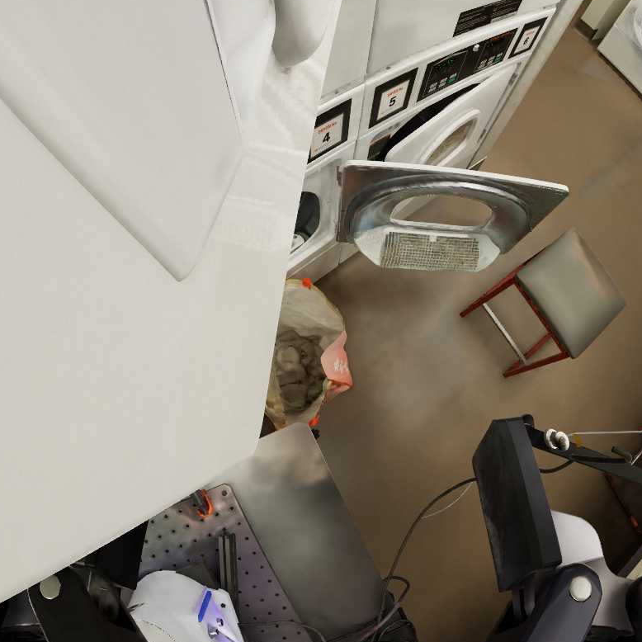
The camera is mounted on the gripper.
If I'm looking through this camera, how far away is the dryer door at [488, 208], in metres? 1.07 metres
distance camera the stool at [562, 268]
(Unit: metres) 1.26 metres
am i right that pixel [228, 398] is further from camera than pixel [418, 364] no
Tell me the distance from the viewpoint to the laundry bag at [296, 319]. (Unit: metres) 1.51 metres
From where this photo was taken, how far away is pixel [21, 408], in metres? 0.03 metres
